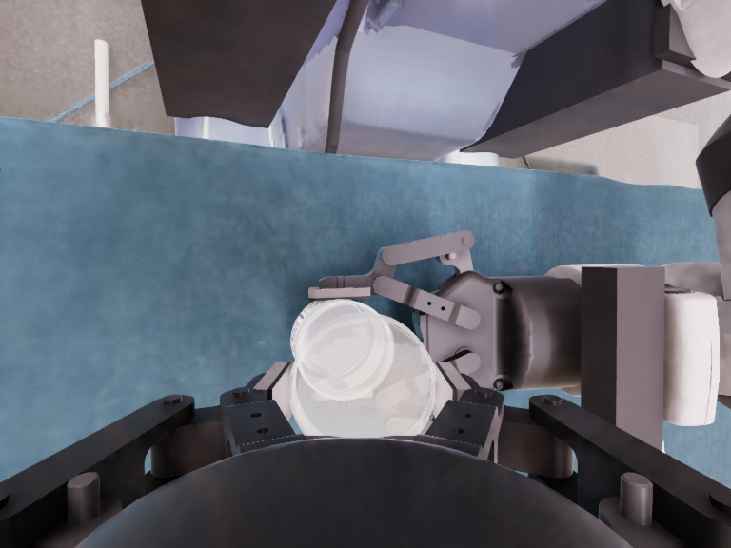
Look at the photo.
Prompt: Looking at this photo, what's the depth of the spot at (88, 297) (centimeters)?
Response: Close to 21cm.

Prompt: How far is the spot at (108, 370) from me, looking through this camera (centimeters)?
Response: The depth is 22cm.

Prompt: When you look at this picture and think about how far things are from the camera, which would you say is nearer, the spot at (194, 268) or the spot at (237, 97)?
Response: I'd say the spot at (194, 268).

Prompt: how far past the spot at (396, 188) is the spot at (519, 166), depth-wise
[centimeters]
Response: Roughly 103cm farther from the camera.

Prompt: Along the viewing direction, how far away is the spot at (172, 294) (centimeters)?
Response: 23cm, roughly.

Prompt: Estimate the true distance between the spot at (88, 297) and the spot at (519, 166). [centimeters]
Response: My estimate is 135cm.

